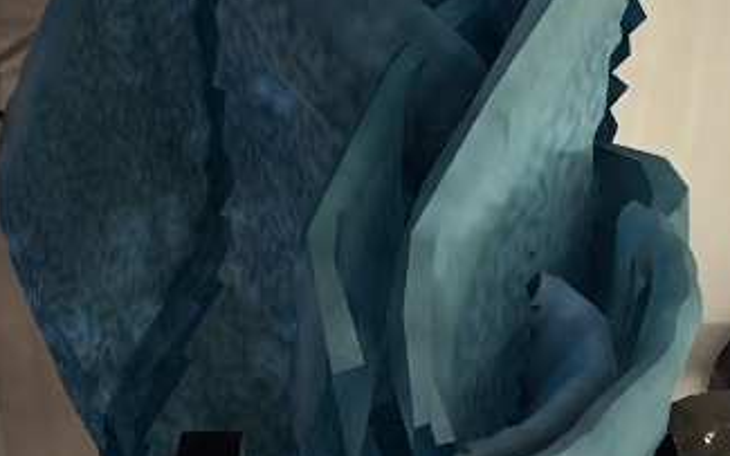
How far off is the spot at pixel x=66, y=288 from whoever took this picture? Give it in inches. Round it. 8in.
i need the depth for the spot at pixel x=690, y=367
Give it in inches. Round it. 15in.
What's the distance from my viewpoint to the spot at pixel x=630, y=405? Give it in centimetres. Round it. 10cm.
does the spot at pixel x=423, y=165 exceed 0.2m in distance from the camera No.
